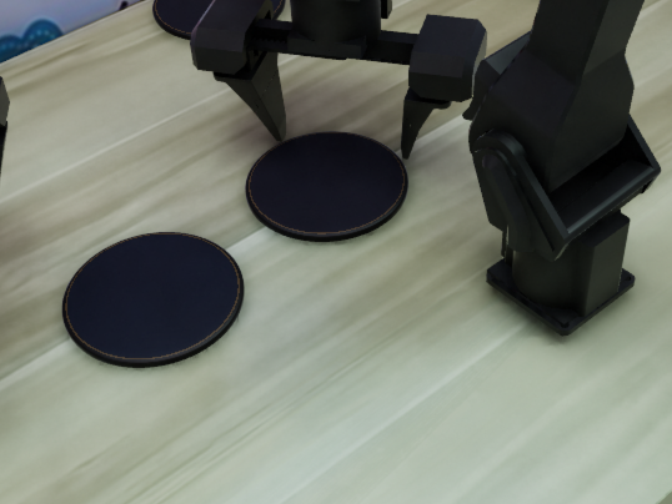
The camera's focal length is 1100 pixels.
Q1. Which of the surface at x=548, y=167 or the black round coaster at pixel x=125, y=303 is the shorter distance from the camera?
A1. the surface at x=548, y=167

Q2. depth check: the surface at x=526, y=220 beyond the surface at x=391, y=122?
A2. nope

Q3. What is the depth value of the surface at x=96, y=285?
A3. roughly 68.1 centimetres

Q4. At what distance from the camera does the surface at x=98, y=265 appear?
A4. roughly 69.4 centimetres

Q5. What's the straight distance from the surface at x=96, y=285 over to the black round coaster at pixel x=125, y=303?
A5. roughly 2.6 centimetres

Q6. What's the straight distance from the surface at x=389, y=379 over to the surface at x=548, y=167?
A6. roughly 15.2 centimetres

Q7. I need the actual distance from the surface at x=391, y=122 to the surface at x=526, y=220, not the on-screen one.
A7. roughly 23.1 centimetres

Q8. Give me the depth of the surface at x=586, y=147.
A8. roughly 58.2 centimetres

